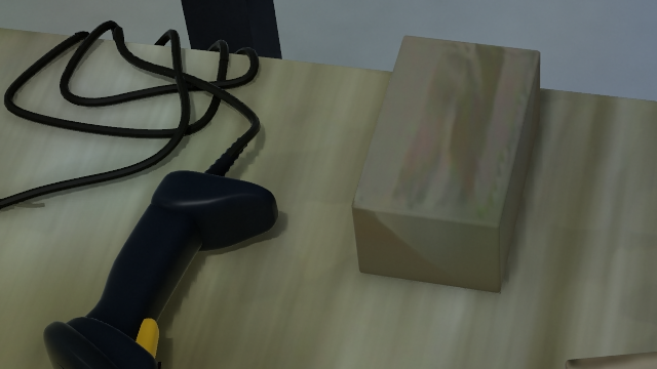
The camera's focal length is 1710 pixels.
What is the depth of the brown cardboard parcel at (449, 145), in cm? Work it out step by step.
Real size ≈ 14.2 cm
Edge pixels: (418, 280), (473, 43)
Size in pixels = sqrt((473 - 418)^2 + (280 - 43)^2) = 243 px
Depth = focal length * real size / size in pixels = 1710 * 14.2 / 243 = 99.9 cm
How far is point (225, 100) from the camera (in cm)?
103.5
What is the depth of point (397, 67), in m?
0.968
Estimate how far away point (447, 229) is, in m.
0.901
